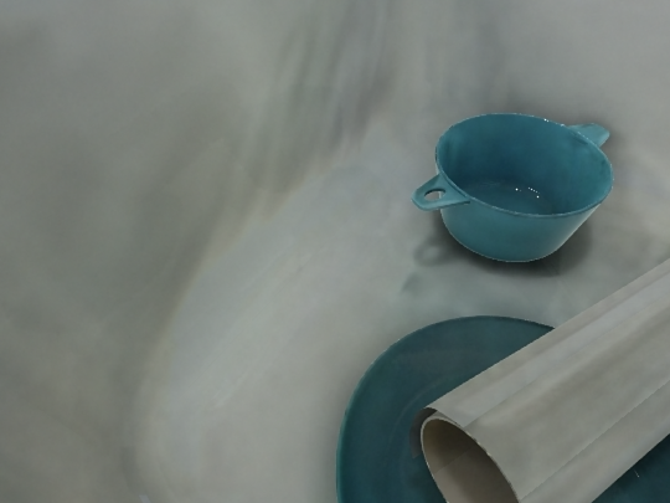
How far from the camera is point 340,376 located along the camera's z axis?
234mm

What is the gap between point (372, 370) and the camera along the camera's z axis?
204mm

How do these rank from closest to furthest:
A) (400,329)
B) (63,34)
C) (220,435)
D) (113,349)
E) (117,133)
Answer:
(63,34) < (117,133) < (113,349) < (220,435) < (400,329)

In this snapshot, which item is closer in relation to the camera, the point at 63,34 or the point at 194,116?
the point at 63,34

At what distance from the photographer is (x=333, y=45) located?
0.243m

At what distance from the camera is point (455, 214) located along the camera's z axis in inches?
10.68

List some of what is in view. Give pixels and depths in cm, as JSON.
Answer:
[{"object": "teal container", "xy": [526, 184], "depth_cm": 32.2}, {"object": "white cardboard tube", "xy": [536, 445], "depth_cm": 13.3}]

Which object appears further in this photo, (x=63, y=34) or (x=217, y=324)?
(x=217, y=324)

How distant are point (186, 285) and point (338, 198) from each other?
11.4 centimetres

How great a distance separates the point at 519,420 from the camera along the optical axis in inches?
5.41

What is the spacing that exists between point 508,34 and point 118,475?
1.063ft

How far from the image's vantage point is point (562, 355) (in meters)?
0.157

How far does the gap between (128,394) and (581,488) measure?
164mm

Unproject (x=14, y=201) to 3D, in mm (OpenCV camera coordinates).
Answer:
(-95, -15, 140)

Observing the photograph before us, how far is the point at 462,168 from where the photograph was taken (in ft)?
1.036

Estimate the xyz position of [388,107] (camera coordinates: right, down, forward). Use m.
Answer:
(0.035, -0.095, 0.312)

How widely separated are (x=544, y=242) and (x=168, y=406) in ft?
0.677

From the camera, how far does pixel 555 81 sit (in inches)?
12.15
